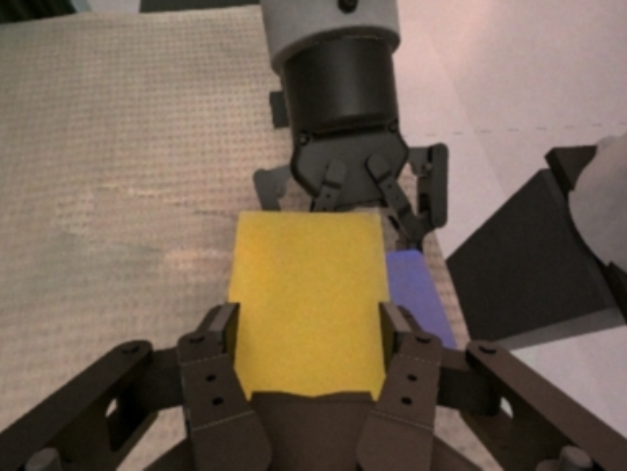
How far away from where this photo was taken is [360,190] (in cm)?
22.8

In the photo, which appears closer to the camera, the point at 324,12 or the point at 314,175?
the point at 324,12

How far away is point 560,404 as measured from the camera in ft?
0.263

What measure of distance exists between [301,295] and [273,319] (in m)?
0.015

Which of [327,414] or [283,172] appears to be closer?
[327,414]

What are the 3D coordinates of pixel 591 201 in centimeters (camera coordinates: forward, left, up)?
(28.5, -23.7, 2.9)

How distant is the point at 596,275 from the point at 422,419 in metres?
0.307

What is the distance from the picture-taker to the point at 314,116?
0.660ft

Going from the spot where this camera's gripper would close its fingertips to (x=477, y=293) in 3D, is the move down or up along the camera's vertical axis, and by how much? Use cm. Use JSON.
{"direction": "down", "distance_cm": 4.3}

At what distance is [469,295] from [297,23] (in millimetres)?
429

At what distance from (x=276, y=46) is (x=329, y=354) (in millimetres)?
179

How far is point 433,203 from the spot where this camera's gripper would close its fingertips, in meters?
0.133

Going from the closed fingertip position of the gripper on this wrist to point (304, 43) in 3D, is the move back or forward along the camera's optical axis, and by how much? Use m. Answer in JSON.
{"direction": "forward", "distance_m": 0.042}

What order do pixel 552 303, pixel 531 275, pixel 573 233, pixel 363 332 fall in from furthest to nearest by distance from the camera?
pixel 531 275
pixel 552 303
pixel 573 233
pixel 363 332

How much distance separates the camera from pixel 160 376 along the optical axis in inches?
3.97

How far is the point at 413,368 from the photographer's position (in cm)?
8.5

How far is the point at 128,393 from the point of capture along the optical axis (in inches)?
3.88

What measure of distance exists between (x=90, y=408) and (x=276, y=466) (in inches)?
1.92

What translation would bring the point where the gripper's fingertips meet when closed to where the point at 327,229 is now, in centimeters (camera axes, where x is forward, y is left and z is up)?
(0.4, -0.8, 4.0)

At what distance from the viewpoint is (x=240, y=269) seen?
0.480 feet

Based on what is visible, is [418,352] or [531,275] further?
[531,275]

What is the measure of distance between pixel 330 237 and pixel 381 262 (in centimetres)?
2.6

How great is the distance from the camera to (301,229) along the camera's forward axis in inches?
6.13

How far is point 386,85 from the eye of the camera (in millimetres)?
202

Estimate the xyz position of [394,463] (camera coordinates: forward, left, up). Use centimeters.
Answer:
(5.5, -1.3, -3.8)

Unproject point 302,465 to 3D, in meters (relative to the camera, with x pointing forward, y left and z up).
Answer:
(0.064, 0.002, -0.044)

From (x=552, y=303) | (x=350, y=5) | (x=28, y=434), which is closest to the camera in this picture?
(x=28, y=434)
